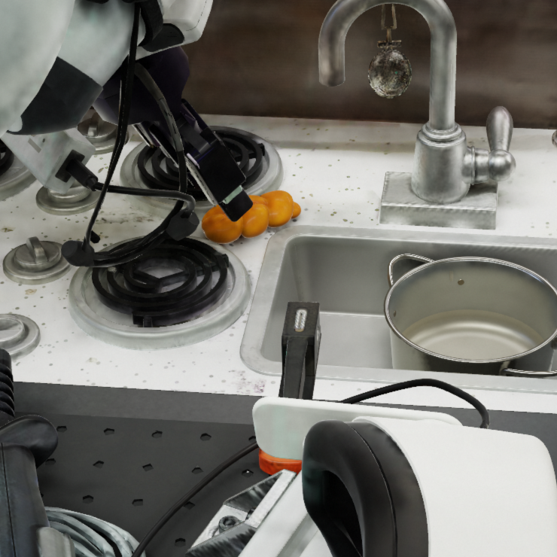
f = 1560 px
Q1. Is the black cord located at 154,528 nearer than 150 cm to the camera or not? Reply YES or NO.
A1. YES

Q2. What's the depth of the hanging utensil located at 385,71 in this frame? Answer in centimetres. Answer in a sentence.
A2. The hanging utensil located at 385,71 sits 126.9 cm from the camera.

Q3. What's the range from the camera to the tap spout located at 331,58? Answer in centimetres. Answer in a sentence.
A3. From the lens, the tap spout located at 331,58 is about 115.1 cm away.

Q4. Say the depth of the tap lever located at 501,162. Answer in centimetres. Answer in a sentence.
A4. From where the picture was taken, the tap lever located at 501,162 is about 120.0 cm away.

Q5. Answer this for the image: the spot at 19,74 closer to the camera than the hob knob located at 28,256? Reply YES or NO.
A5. YES

